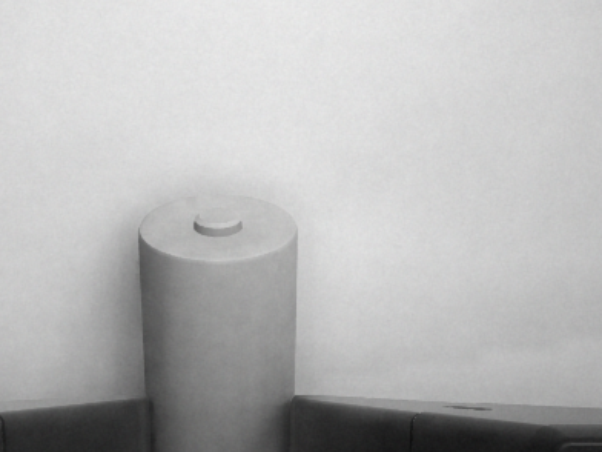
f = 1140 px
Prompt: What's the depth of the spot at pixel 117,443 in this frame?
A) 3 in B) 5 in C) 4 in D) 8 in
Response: C

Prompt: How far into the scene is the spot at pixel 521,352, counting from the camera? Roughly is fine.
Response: 5 in.

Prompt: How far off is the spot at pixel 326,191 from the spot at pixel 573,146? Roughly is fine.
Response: 1 in.

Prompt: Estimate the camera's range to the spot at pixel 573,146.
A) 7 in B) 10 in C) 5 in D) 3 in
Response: C

